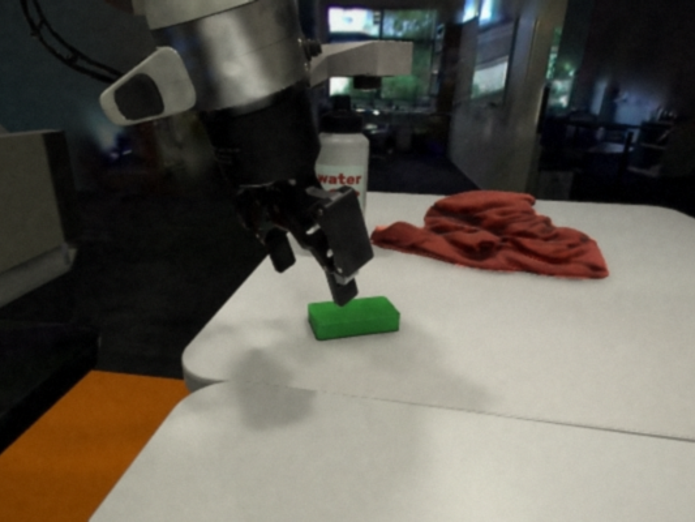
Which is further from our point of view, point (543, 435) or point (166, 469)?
point (543, 435)

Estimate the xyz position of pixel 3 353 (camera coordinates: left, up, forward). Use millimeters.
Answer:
(305, -81, 367)

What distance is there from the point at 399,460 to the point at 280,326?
0.765 ft

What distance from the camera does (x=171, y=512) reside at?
27.4 centimetres

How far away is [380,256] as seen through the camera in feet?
2.464

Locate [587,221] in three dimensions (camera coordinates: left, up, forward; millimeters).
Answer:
(-548, 91, 1006)

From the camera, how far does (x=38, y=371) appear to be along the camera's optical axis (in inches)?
13.65

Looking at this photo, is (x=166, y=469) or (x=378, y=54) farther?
(x=166, y=469)

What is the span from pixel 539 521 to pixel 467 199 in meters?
0.862

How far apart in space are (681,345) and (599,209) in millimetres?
699

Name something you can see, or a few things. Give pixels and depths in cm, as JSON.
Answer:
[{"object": "green eraser", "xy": [333, 321], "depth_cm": 48.7}, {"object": "red cloth", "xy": [471, 238], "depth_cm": 78.7}]

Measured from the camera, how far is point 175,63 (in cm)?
23.7

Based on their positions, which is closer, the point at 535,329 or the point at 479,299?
the point at 535,329

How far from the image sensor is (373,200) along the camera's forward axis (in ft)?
3.781

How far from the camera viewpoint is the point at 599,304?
0.599m

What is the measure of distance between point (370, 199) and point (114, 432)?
105.4 cm

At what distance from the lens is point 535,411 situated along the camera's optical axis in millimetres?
390

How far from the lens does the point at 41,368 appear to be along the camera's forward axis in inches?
13.78
